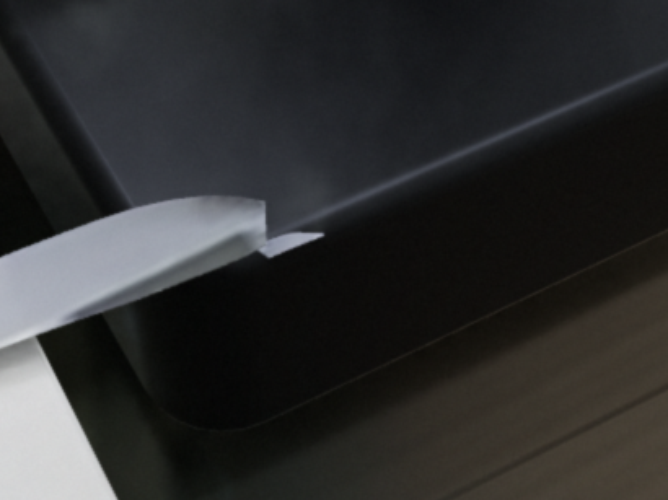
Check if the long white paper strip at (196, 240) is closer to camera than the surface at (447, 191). yes
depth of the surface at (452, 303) 1036 millimetres from the camera.
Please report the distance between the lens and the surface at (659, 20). Looks like 980 millimetres.
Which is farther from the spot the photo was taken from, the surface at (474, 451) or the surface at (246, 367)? The surface at (474, 451) lies farther out.
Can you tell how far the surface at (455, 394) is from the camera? 1146 millimetres, roughly.
